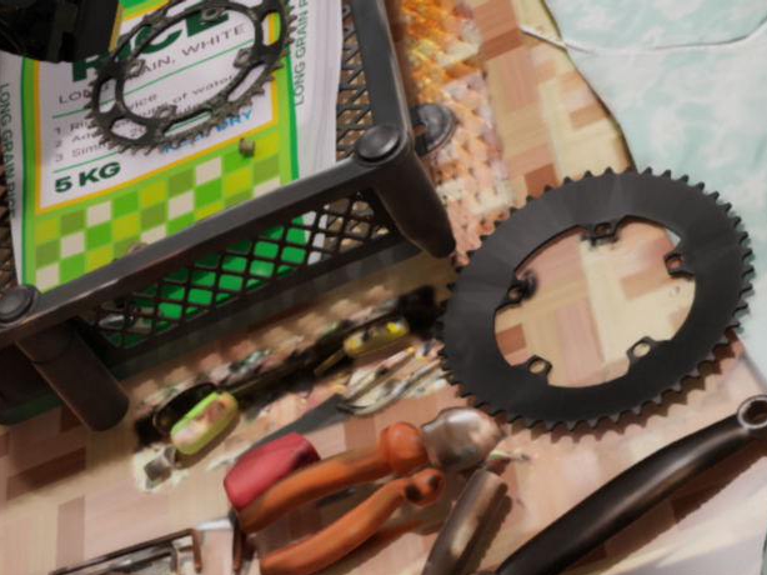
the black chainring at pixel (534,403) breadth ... 18 cm
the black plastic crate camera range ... 109 cm
